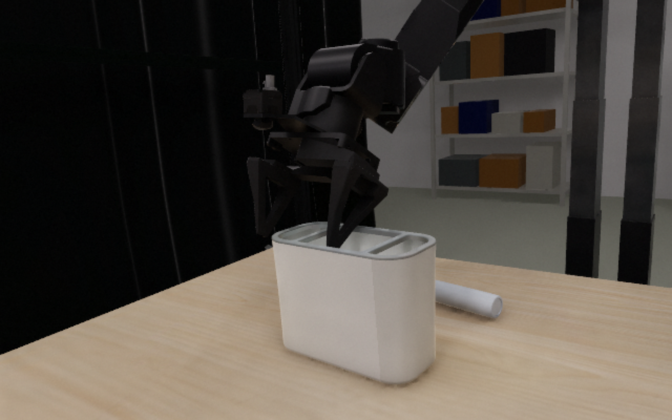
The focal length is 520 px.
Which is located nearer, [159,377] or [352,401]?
[352,401]

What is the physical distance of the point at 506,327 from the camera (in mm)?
528

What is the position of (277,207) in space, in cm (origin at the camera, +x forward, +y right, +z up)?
(55.4, -6.2, 0.3)

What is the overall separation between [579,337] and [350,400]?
23.6 centimetres

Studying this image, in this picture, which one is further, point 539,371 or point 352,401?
point 539,371

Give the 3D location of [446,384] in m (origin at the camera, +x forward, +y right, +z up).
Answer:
(0.430, 0.091, -0.143)

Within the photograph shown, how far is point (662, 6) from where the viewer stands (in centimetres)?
88.7

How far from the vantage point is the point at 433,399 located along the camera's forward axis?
410 mm

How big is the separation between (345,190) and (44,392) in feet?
1.035

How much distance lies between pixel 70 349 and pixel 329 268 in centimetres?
29.7

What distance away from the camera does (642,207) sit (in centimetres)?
96.3

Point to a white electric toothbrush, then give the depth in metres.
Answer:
(460, 295), 0.565 metres

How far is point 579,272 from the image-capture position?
1.047 m

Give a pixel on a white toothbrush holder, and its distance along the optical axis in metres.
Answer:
(372, 280), 0.415 metres

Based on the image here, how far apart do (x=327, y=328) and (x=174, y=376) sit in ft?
0.472

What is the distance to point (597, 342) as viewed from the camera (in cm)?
48.5

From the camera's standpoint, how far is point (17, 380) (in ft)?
1.569

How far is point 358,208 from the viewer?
19.48 inches

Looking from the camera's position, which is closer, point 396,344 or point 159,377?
point 396,344
